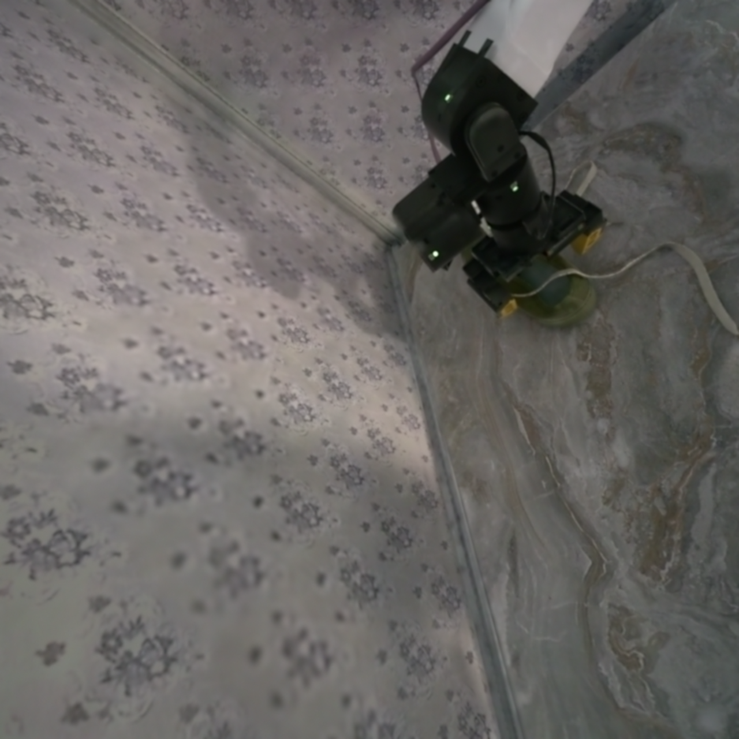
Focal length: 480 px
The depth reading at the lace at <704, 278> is 48 centimeters.
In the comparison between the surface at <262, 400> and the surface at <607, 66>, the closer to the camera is the surface at <262, 400>.
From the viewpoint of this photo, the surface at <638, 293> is 52 centimeters away.
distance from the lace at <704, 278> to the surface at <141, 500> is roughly 55 centimeters
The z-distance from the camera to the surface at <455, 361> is 68 centimeters.
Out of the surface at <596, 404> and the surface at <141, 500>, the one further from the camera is the surface at <596, 404>.
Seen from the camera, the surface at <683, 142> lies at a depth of 55 centimeters.
